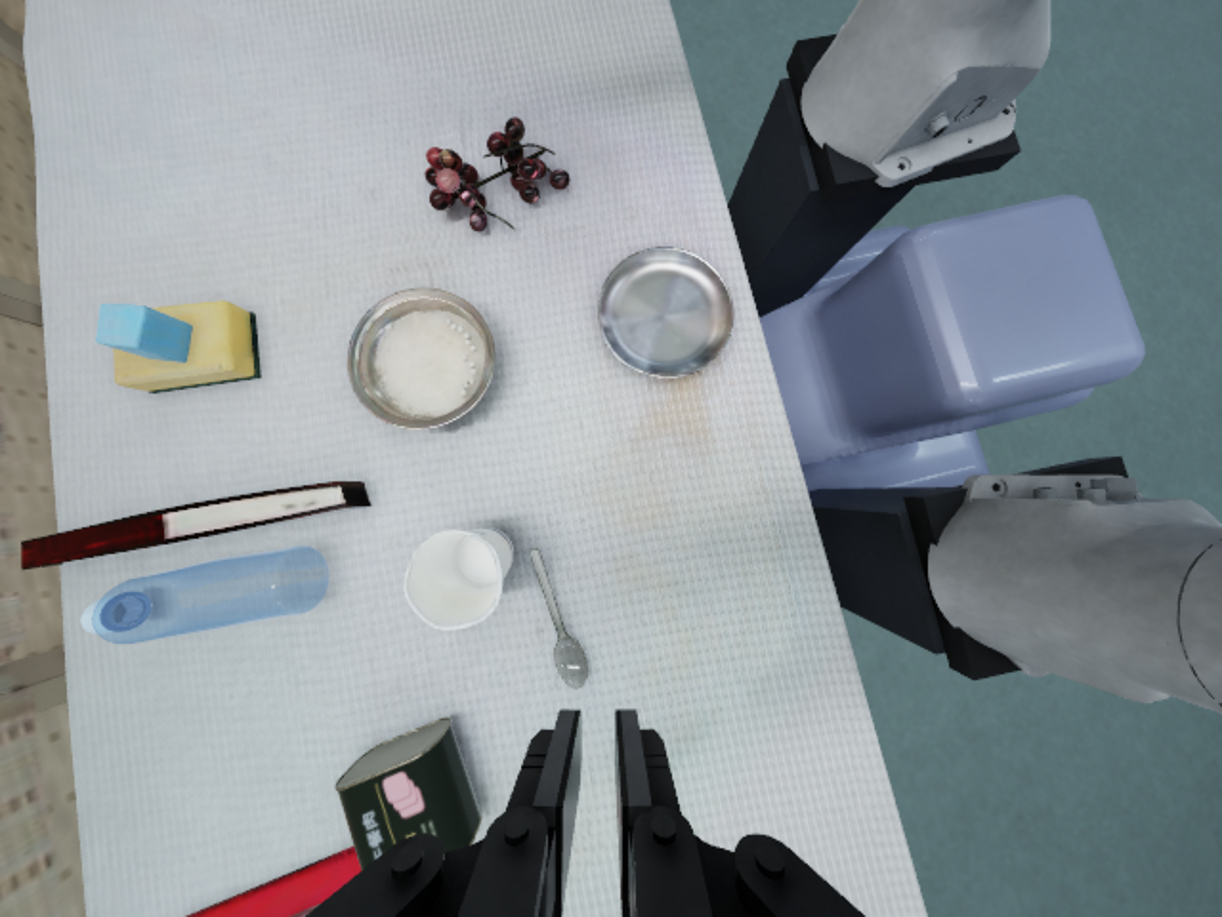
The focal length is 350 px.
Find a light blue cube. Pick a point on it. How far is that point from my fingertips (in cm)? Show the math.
Where the fingertips would meet: pixel (597, 755), depth ≈ 10.5 cm
Light blue cube: pixel (159, 331), depth ≈ 31.3 cm
Ahead = object depth − fingertip depth = 31.3 − 10.5 = 20.8 cm
Right of the fingertips ≈ -39.4 cm
Down from the fingertips ≈ -20.1 cm
Total distance = √(ahead² + right² + down²) = √(20.8² + (-39.4)² + (-20.1)²) = 48.9 cm
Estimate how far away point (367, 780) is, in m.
0.283
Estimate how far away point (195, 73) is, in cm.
39.4
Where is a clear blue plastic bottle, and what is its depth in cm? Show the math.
Location: (197, 587)
Opposite edges: (203, 561), (216, 628)
Span in the image = √((216 − 203)² + (628 − 561)²) = 68 px
Actual span ≈ 5.7 cm
Distance = focal length × actual span / span in the image = 350 × 5.7 / 68 = 29.3 cm
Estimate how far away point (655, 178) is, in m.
0.389
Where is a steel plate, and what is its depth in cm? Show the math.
Location: (657, 310)
Opposite edges: (598, 312), (735, 312)
Span in the image = 735 − 598 = 137 px
Actual span ≈ 14.0 cm
Distance = focal length × actual span / span in the image = 350 × 14.0 / 137 = 35.8 cm
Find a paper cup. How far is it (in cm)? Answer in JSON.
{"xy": [466, 589], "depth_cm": 32.7}
